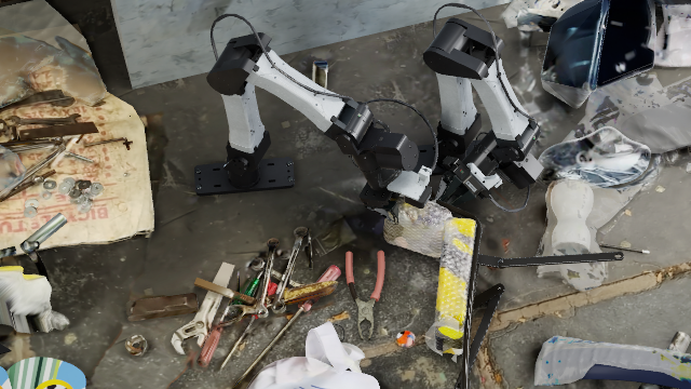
Q1. For this image, determine the depth of the point at (484, 7).
a. 6.9 metres
b. 4.8 metres
c. 2.3 metres
d. 3.3 metres
A1. b

Q2. What's the z-distance of the beige sack at (119, 219) from the camera?
a. 1.1 metres
b. 2.8 metres
c. 1.7 metres
d. 4.5 metres
A2. d

Q3. What depth would a depth sensor at the camera report for the dark blue container at (571, 68)?
a. 6.4 metres
b. 3.1 metres
c. 9.2 metres
d. 4.5 metres
A3. d

Q4. depth of the point at (52, 4)
a. 4.8 metres
b. 0.6 metres
c. 2.4 metres
d. 1.2 metres
A4. a

